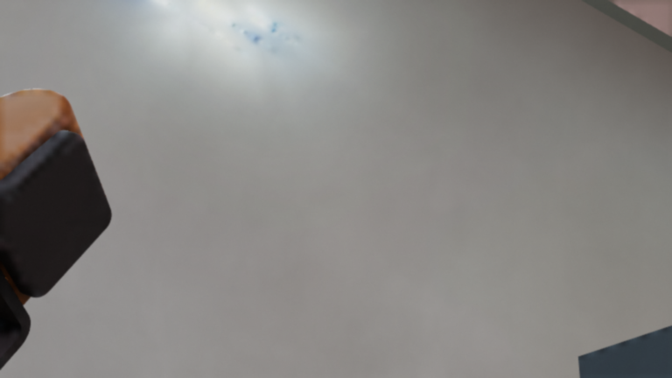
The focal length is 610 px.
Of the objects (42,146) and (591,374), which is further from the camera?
(42,146)

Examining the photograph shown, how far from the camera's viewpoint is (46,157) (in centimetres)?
9.5

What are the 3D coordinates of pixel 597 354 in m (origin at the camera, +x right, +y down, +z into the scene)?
(0.010, 0.006, 0.023)

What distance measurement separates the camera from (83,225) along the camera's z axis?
107 mm

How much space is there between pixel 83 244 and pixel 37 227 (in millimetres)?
13

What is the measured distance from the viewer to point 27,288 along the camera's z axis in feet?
0.323

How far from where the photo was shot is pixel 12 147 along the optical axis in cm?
9.5

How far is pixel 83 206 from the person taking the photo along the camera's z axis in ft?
0.346

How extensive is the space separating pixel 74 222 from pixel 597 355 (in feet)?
0.321

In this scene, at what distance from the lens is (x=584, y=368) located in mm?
24

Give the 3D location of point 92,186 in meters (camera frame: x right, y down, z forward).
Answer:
(-0.043, 0.000, 0.106)

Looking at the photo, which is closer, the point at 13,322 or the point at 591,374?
the point at 591,374

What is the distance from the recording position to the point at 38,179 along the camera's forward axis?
0.309ft

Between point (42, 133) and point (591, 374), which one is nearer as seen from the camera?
point (591, 374)

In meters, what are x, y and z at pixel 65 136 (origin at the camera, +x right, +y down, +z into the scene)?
(-0.044, -0.009, 0.099)

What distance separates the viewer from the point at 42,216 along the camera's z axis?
0.097 m

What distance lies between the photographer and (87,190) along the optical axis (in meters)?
0.105
